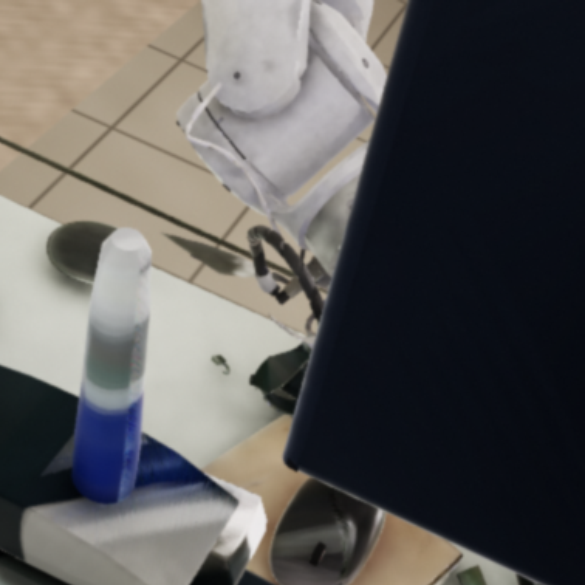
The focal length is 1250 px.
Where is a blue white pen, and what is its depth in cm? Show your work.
Location: (119, 352)
Edges: (83, 363), (145, 368)
Span in pixels = sqrt((145 - 83)^2 + (368 - 363)^2) = 62 px
Actual span: about 1.8 cm
Distance = focal length * actual span / span in pixels = 1250 * 1.8 / 62 = 36.3 cm
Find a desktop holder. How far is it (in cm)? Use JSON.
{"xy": [124, 553], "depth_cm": 41.9}
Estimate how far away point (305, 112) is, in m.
0.655
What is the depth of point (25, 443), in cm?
43.3
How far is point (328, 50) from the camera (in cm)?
64.6
